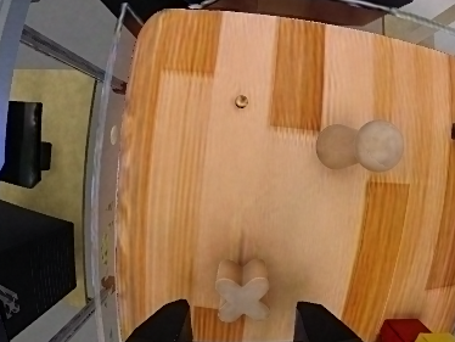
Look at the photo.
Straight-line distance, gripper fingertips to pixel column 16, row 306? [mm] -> about 229 millimeters
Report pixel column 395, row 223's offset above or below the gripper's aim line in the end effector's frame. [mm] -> 33 millimeters up
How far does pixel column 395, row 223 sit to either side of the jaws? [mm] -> 91 millimeters right
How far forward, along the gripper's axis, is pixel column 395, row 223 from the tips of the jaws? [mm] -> about 37 millimeters
